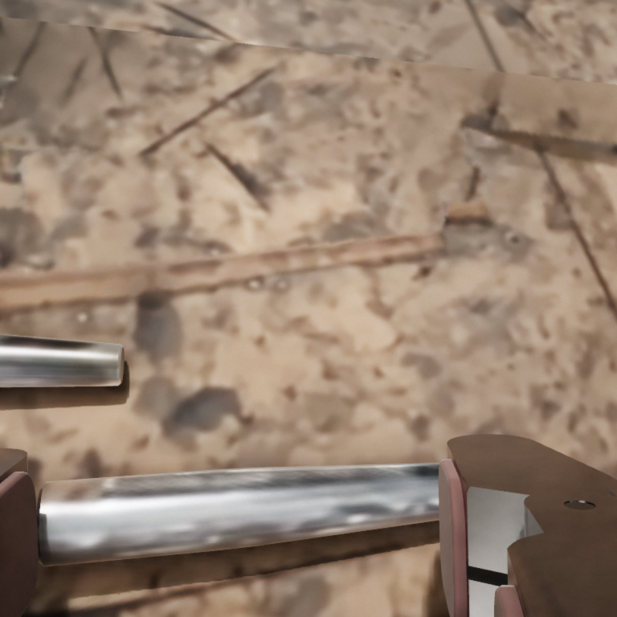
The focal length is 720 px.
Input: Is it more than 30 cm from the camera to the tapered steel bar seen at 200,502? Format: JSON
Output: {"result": false}
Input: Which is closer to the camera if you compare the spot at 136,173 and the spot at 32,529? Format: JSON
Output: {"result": "spot at 32,529"}
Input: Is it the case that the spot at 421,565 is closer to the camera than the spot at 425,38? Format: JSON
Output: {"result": true}
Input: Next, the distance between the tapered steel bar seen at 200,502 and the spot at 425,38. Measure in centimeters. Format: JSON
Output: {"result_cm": 19.3}
